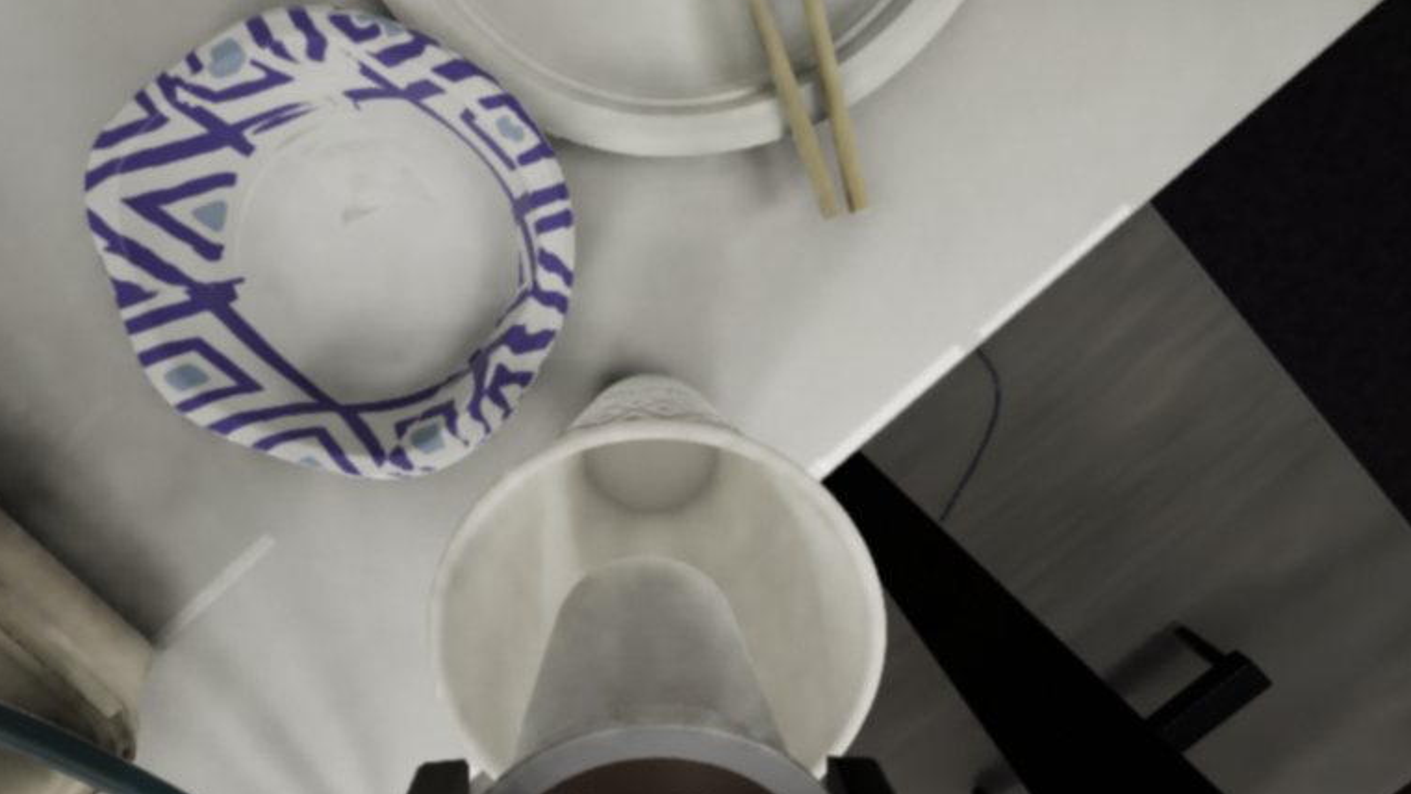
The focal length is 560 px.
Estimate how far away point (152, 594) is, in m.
0.233
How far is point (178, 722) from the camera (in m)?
0.241
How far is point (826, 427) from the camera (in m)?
0.221
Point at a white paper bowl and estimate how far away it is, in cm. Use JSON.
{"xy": [284, 184], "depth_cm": 20.7}
